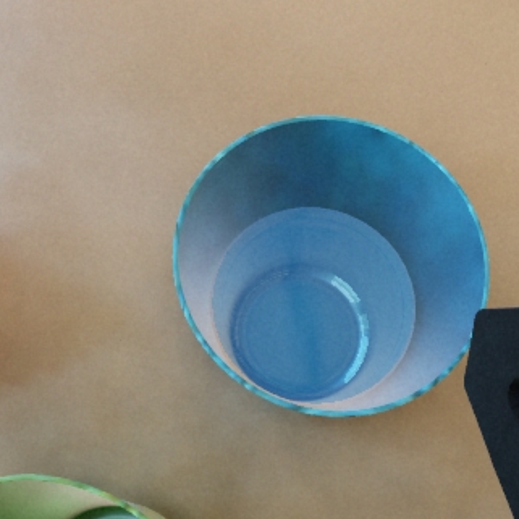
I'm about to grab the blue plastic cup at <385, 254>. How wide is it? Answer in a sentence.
The span of the blue plastic cup at <385, 254> from edge to edge is 79 mm.
